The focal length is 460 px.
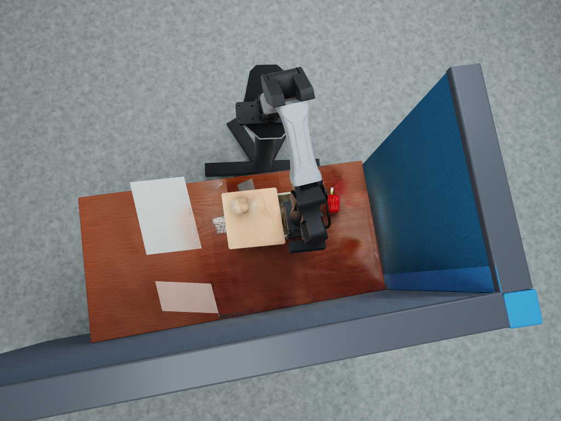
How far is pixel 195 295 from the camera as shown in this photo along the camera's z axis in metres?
1.322

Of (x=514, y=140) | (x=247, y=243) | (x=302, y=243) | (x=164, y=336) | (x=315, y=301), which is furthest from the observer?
(x=514, y=140)

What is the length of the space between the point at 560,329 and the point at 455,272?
1671mm

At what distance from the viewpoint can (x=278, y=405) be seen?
202.9 centimetres

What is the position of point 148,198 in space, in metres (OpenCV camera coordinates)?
(-0.391, -0.037, 1.359)

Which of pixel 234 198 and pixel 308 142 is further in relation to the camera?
pixel 234 198

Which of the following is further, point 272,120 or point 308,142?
point 272,120

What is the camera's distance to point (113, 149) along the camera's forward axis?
216.7 cm

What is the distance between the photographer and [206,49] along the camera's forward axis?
2.277 metres

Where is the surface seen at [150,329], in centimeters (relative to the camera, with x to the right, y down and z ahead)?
(-36.9, 33.6, 130.0)

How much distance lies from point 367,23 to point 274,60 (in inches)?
20.75

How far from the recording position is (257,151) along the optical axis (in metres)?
1.808

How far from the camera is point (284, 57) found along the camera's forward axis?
229.5 cm

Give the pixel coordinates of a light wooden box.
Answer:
(255, 229)

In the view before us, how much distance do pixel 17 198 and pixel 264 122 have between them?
4.532 feet

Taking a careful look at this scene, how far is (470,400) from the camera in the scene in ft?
6.832

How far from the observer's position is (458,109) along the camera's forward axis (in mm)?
778

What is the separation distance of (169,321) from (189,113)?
1.208 m
